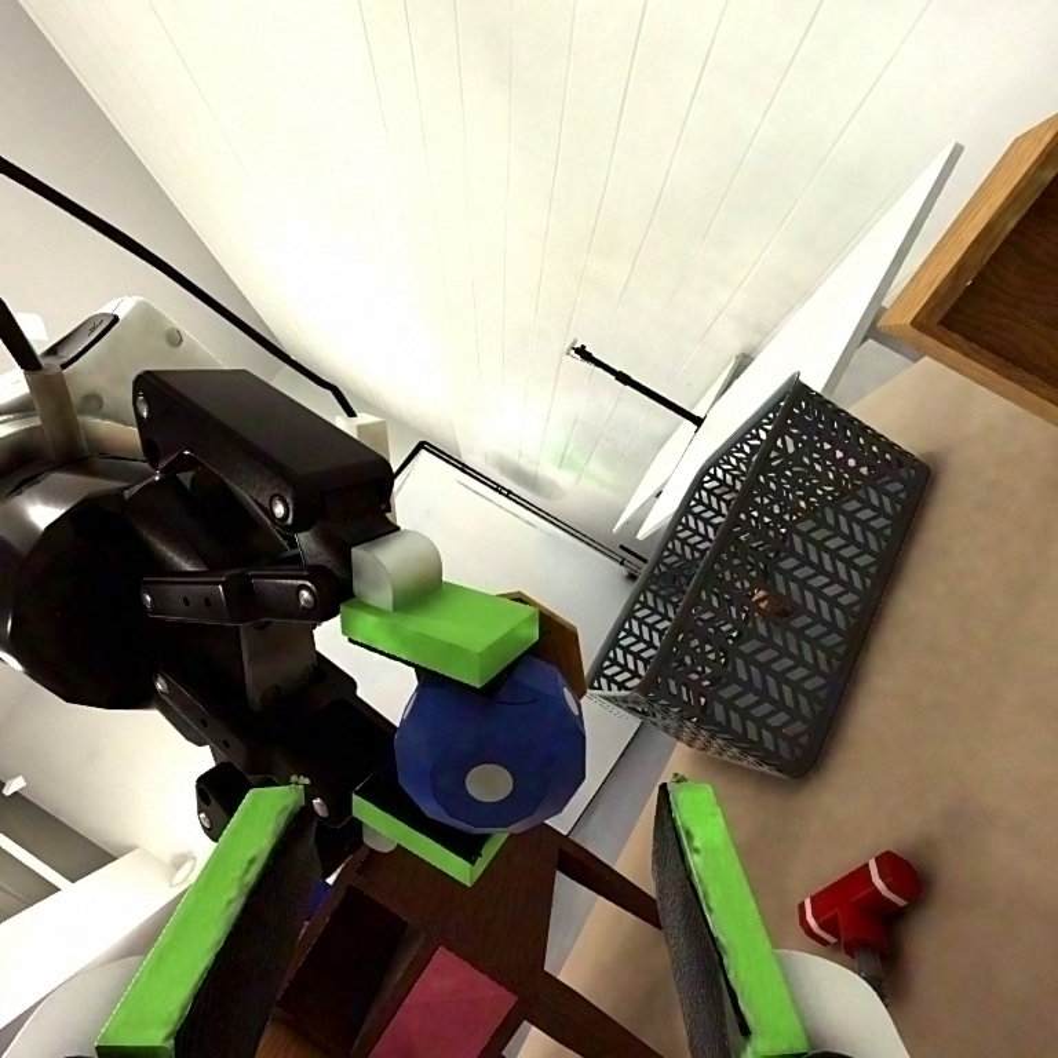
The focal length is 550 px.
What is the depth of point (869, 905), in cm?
26.0
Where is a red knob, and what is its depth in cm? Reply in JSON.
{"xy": [871, 890], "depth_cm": 25.9}
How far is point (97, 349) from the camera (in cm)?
18.9
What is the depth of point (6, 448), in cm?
16.4
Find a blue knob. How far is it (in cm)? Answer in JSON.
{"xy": [537, 748], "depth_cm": 10.3}
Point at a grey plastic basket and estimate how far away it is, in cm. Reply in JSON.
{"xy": [758, 726], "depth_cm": 37.4}
